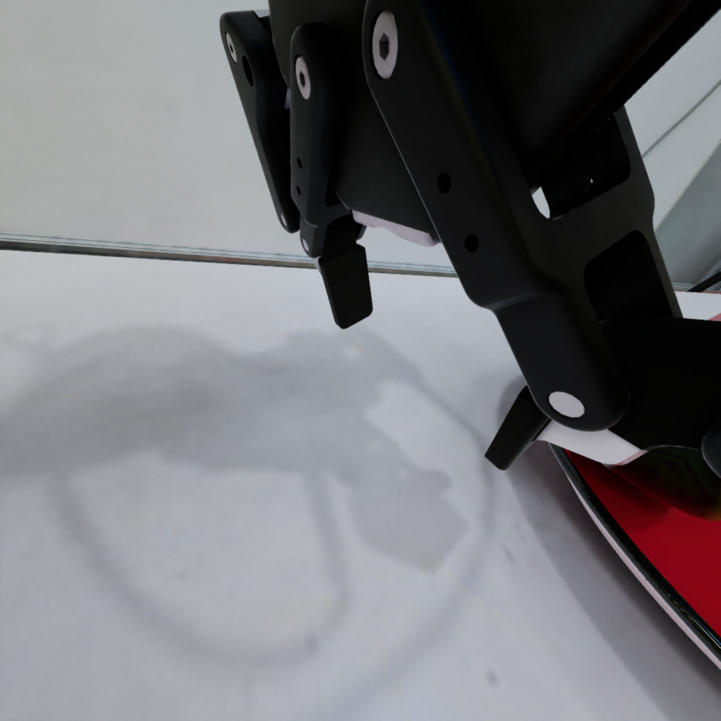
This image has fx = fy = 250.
**Question:** how much farther is the spot at (123, 241) compared to the spot at (449, 88)
Options: 11.6 inches | 6.9 inches | 33.2 inches | 19.6 inches
**Answer:** 19.6 inches

**Question:** Work out how far the spot at (572, 453) is from the camera's viewpoint.
Options: 5.5 inches | 2.8 inches | 10.7 inches
**Answer:** 5.5 inches

**Question:** Looking at this photo, is the spot at (250, 107) farther from the camera than the spot at (584, 38)?
Options: No | Yes
**Answer:** Yes

